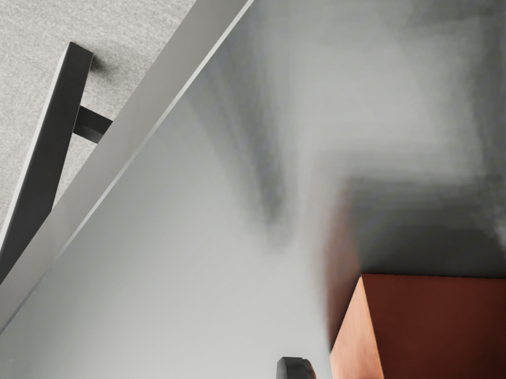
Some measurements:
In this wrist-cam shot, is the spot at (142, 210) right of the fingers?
No.
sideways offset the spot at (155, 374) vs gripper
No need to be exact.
Left 0.06 m.
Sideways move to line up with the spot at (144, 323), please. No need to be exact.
Left 0.06 m.
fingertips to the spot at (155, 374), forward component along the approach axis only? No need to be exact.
Approx. 0.03 m.
